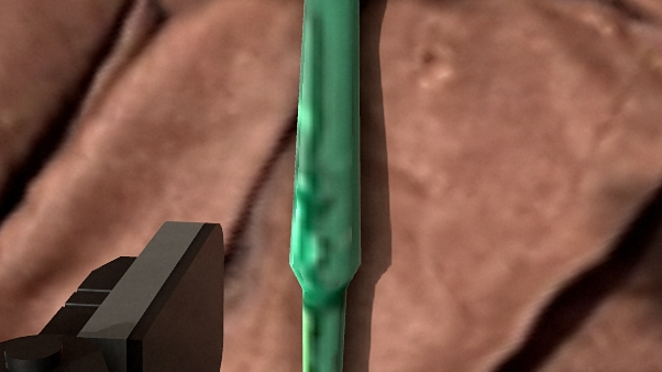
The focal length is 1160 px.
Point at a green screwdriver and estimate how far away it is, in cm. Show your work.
Location: (330, 2)
Endpoints: (296, 159), (359, 159)
Size in pixels = 359 - 296 = 63 px
Physical size: about 1.4 cm
Distance from the camera = focal length * physical size / size in pixels = 1160 * 1.4 / 63 = 25.8 cm
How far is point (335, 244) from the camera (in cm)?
25.0
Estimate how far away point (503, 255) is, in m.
0.266
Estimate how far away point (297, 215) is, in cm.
25.1
